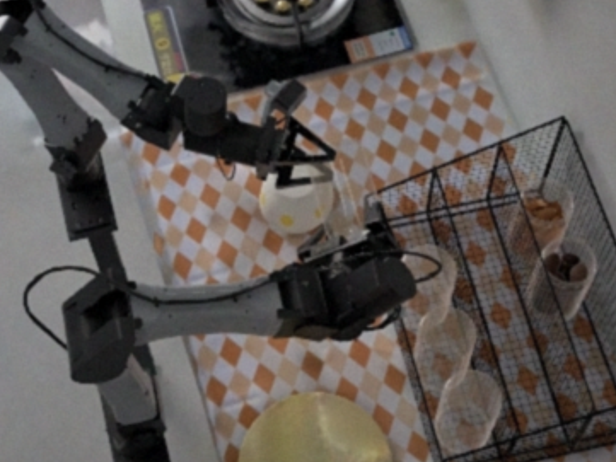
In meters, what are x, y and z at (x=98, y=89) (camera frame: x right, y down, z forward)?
(-0.283, -0.191, 1.616)

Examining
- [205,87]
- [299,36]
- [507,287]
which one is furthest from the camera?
[299,36]

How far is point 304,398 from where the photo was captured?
175.5 cm

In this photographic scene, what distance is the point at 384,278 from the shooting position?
1.422m

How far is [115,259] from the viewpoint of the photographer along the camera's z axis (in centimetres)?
217.6

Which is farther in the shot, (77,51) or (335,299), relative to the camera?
(77,51)

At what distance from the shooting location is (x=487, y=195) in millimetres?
1901

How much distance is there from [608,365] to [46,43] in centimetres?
92.3

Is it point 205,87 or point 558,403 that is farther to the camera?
point 558,403

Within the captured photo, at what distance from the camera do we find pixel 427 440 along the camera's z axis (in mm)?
1726

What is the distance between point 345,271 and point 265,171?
226 millimetres

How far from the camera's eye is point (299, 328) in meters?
1.419

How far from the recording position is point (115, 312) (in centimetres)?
138.5

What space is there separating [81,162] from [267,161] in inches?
14.59

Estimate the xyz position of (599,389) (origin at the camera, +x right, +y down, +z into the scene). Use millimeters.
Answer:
(422, 230, 1764)

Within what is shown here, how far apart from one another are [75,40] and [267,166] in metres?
0.307

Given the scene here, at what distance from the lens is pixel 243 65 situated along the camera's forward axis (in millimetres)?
2055
